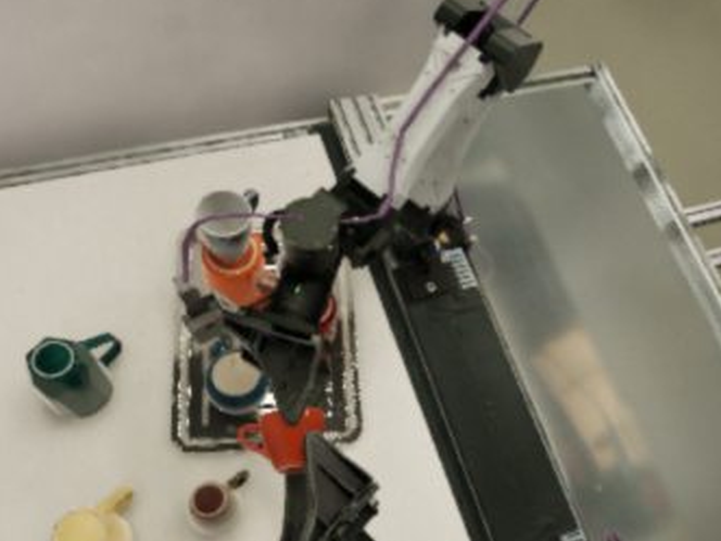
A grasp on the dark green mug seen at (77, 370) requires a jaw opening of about 102 mm.
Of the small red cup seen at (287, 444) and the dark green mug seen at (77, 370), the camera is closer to the small red cup.
